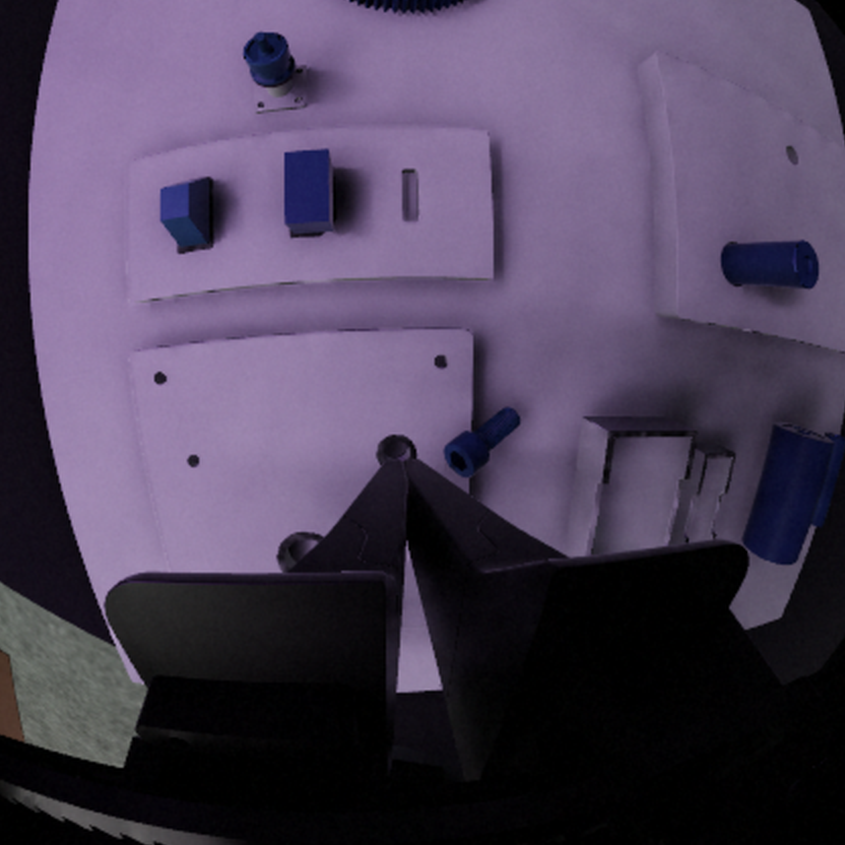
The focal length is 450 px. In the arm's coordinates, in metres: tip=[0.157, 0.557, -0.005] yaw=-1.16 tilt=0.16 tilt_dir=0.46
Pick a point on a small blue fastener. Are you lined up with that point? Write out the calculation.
Small blue fastener: pixel (464, 453)
Going straight down, the gripper lands at: (391, 435)
Gap right in the image ≈ 0.020 m
Gap up in the image ≈ 0.000 m
Image right, in the arm's axes = (cos(yaw), sin(yaw)) = (cos(-1.16), sin(-1.16)) = (0.399, -0.917)
Image up, in the arm's axes = (-sin(yaw), cos(yaw)) = (0.917, 0.399)
Move = gap right × image right + gap up × image up = 0.020 × (0.399, -0.917) + 0.000 × (0.917, 0.399) = (0.008, -0.018) m
Target = tip + move = (0.157, 0.557) + (0.008, -0.018) = (0.165, 0.539) m
Distance to move = √(0.008² + (-0.018)²) = 0.01970 m
Lined up (within 0.02 m)? 0.01970 < 0.02, so yes
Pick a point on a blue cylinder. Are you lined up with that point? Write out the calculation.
Blue cylinder: pixel (740, 269)
Going straight down, the gripper lands at: (391, 435)
Gap right in the image ≈ 0.121 m
Gap up in the image ≈ 0.066 m
Image right, in the arm's axes = (cos(yaw), sin(yaw)) = (cos(-1.16), sin(-1.16)) = (0.399, -0.917)
Image up, in the arm's axes = (-sin(yaw), cos(yaw)) = (0.917, 0.399)
Move = gap right × image right + gap up × image up = 0.121 × (0.399, -0.917) + 0.066 × (0.917, 0.399) = (0.109, -0.085) m
Target = tip + move = (0.157, 0.557) + (0.109, -0.085) = (0.266, 0.472) m
Distance to move = √(0.109² + (-0.085)²) = 0.138 m
Lined up (within 0.02 m)? 0.138 ≥ 0.02, so no
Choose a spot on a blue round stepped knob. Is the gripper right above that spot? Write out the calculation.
Blue round stepped knob: pixel (271, 66)
Going straight down, the gripper lands at: (391, 435)
Gap right in the image ≈ -0.032 m
Gap up in the image ≈ 0.115 m
Image right, in the arm's axes = (cos(yaw), sin(yaw)) = (cos(-1.16), sin(-1.16)) = (0.399, -0.917)
Image up, in the arm's axes = (-sin(yaw), cos(yaw)) = (0.917, 0.399)
Move = gap right × image right + gap up × image up = -0.032 × (0.399, -0.917) + 0.115 × (0.917, 0.399) = (0.093, 0.075) m
Target = tip + move = (0.157, 0.557) + (0.093, 0.075) = (0.250, 0.632) m
Distance to move = √(0.093² + 0.075²) = 0.119 m
Lined up (within 0.02 m)? 0.119 ≥ 0.02, so no
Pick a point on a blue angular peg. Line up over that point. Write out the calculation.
Blue angular peg: pixel (193, 193)
Going straight down, the gripper lands at: (391, 435)
Gap right in the image ≈ -0.055 m
Gap up in the image ≈ 0.080 m
Image right, in the arm's axes = (cos(yaw), sin(yaw)) = (cos(-1.16), sin(-1.16)) = (0.399, -0.917)
Image up, in the arm's axes = (-sin(yaw), cos(yaw)) = (0.917, 0.399)
Move = gap right × image right + gap up × image up = -0.055 × (0.399, -0.917) + 0.080 × (0.917, 0.399) = (0.051, 0.082) m
Target = tip + move = (0.157, 0.557) + (0.051, 0.082) = (0.208, 0.639) m
Distance to move = √(0.051² + 0.082²) = 0.097 m
Lined up before the move (within 0.02 m)? 0.097 ≥ 0.02, so no
